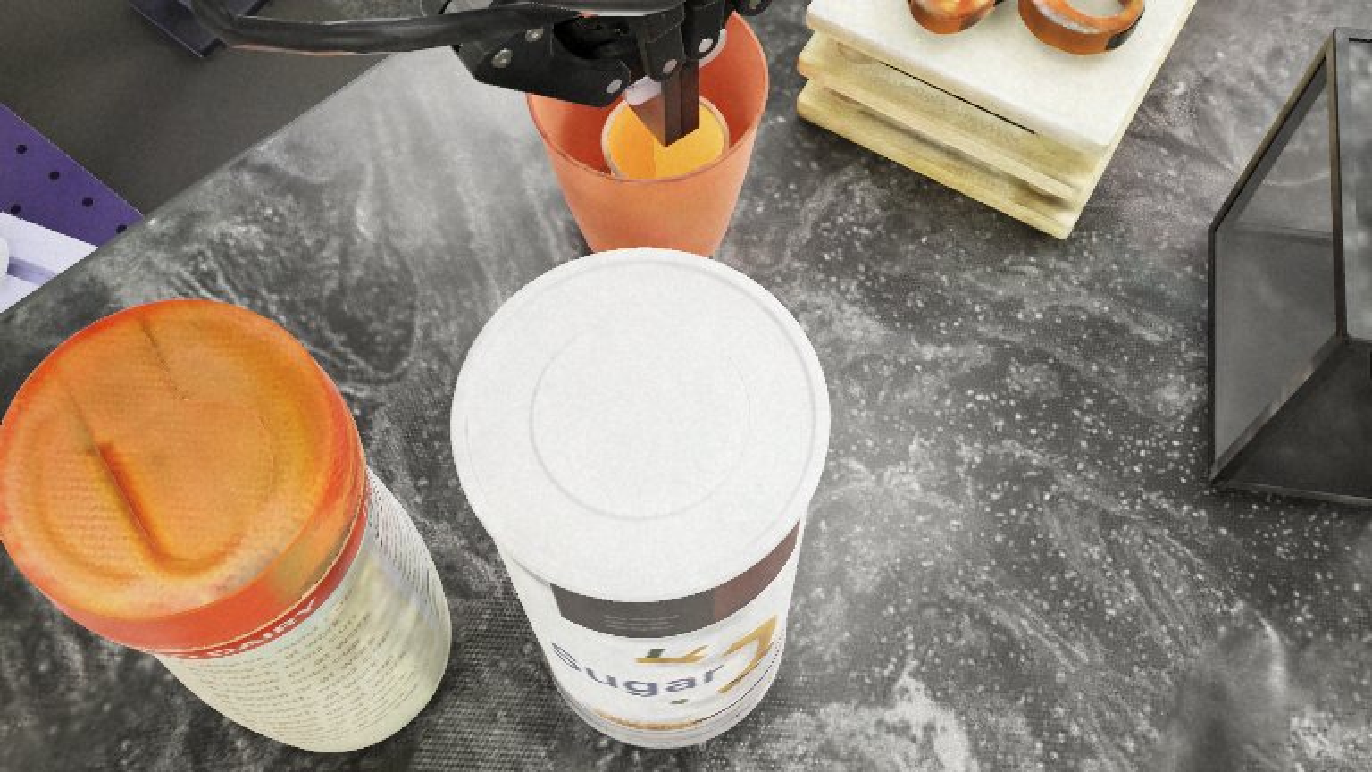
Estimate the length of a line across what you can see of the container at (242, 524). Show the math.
Real size ≈ 6.6 cm
Endpoints: (123, 644), (351, 416)
Size in pixels = √((351 - 123)² + (644 - 416)²) = 322 px
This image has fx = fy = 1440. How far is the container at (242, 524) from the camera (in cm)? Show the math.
Distance = focal length × real size / size in pixels = 1440 × 6.6 / 322 = 29.5 cm
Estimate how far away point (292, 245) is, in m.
0.516
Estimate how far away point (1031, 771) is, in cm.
43.8
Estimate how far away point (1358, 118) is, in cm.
40.0
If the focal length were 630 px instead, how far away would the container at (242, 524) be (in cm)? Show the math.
Distance = focal length × real size / size in pixels = 630 × 6.6 / 322 = 12.9 cm
